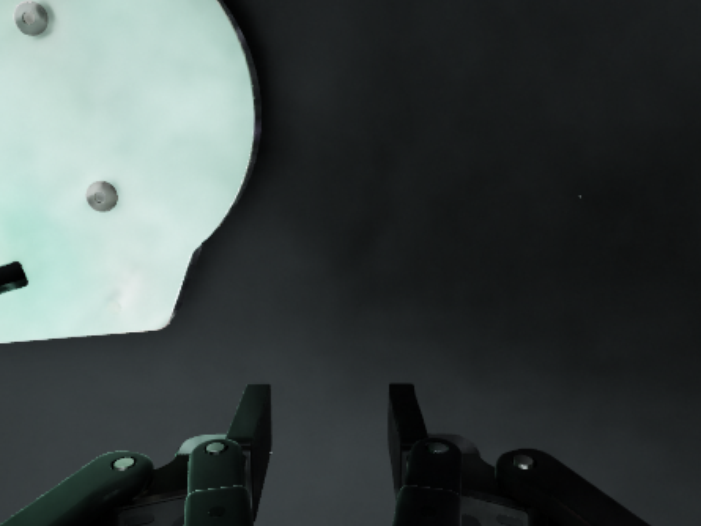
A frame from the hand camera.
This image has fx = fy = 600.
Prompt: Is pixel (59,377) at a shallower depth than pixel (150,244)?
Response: No

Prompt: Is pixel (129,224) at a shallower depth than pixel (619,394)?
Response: Yes

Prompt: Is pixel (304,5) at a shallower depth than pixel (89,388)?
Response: Yes

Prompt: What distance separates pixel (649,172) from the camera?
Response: 25.6 centimeters

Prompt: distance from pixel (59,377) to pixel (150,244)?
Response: 8.9 centimeters

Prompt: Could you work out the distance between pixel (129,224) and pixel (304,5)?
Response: 11.3 centimeters

